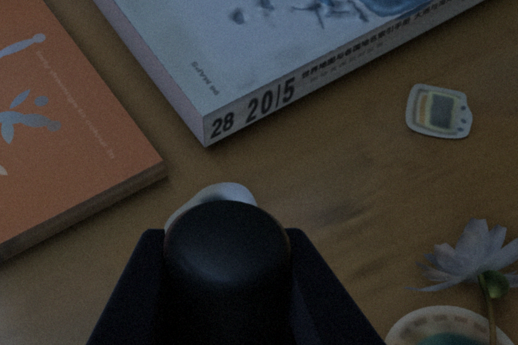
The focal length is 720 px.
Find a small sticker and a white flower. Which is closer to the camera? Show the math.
Small sticker: at (428, 106), depth ≈ 40.5 cm
White flower: at (485, 255), depth ≈ 33.6 cm
Compare the depths: 33.6 < 40.5
Answer: white flower
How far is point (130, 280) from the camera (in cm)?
9.7
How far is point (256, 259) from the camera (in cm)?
9.8
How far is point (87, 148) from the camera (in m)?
0.37
